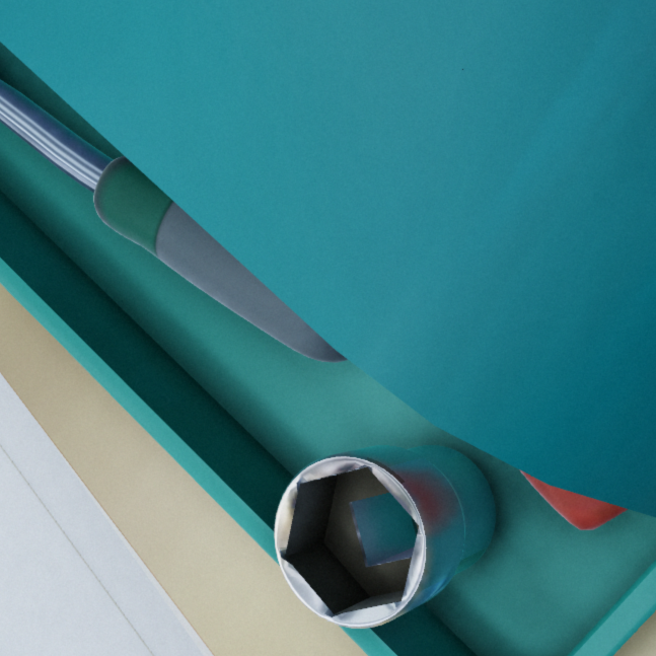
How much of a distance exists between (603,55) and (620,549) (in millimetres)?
189

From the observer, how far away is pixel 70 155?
24.6 cm

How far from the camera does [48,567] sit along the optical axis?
1249 millimetres

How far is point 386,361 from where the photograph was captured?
0.130 feet

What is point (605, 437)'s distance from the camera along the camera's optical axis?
3.7cm

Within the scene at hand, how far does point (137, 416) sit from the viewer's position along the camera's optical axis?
0.760 feet

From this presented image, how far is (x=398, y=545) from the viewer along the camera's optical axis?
21.8 cm

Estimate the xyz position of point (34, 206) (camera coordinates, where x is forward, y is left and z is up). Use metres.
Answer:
(0.273, 0.070, 0.029)

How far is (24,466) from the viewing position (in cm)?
126.3

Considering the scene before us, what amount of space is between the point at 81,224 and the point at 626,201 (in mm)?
244

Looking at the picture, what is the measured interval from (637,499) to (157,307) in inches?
8.78

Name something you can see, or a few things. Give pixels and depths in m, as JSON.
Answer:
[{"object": "large silver socket", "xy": [356, 552], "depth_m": 0.206}]

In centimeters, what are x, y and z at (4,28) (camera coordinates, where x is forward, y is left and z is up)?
(4.8, 1.3, 1.2)

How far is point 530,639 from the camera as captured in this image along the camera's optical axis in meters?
0.214
